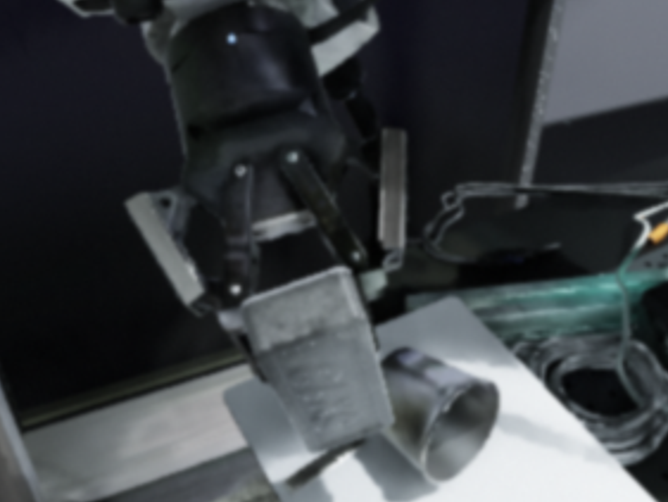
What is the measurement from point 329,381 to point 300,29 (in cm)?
17.5

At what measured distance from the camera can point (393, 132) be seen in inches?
14.57

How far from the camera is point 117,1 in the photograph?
0.318m

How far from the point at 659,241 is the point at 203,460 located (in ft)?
3.243

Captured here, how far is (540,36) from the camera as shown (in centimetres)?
145.7

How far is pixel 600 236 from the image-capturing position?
767 millimetres

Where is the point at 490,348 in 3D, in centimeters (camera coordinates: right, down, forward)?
(11.9, 7.3, 55.9)

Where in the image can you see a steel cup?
(436, 400)

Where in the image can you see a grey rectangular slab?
(326, 388)

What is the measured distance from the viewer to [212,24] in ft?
1.204

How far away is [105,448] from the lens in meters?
1.471

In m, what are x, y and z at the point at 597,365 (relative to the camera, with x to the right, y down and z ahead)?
(0.216, 0.093, 0.603)

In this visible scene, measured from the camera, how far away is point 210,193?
37.3 cm

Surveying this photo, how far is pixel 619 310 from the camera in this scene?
2.029ft
